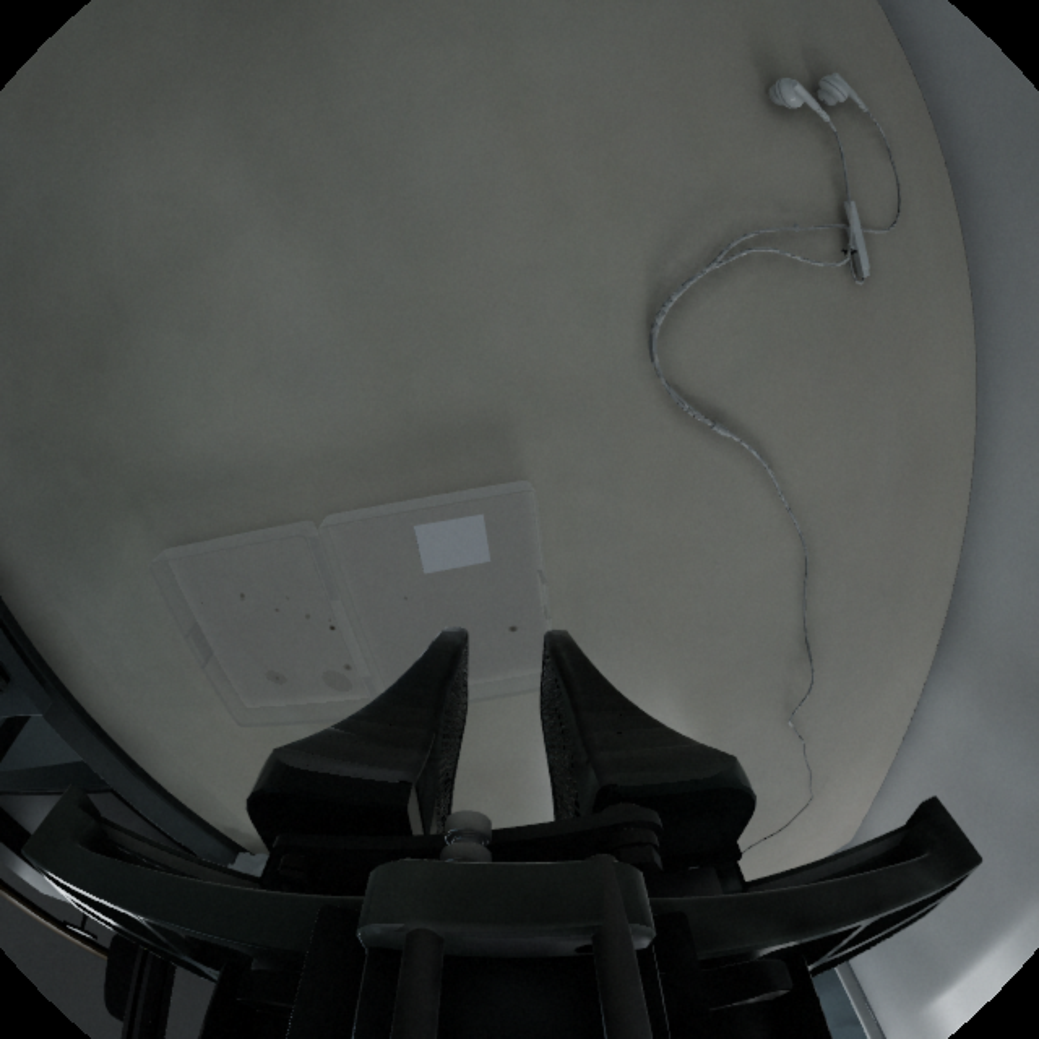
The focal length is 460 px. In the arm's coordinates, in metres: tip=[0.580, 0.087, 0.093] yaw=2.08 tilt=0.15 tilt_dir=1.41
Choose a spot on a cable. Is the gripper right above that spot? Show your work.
Cable: pixel (716, 429)
Spot straight below the gripper: (481, 525)
Gap right in the image ≈ 0.103 m
Gap up in the image ≈ 0.045 m
Image right, in the arm's axes = (cos(yaw), sin(yaw)) = (cos(2.08), sin(2.08)) = (-0.487, 0.873)
Image up, in the arm's axes = (-sin(yaw), cos(yaw)) = (-0.873, -0.487)
Move = gap right * image right + gap up * image up = 0.103 * (-0.487, 0.873) + 0.045 * (-0.873, -0.487) = (-0.089, 0.068) m
Goal = tip + move = (0.580, 0.087) + (-0.089, 0.068) = (0.491, 0.155) m
Distance to move = sqrt((-0.089)^2 + 0.068^2) = 0.112 m
Lined up (within 0.02 m)? 0.112 >= 0.02, so no
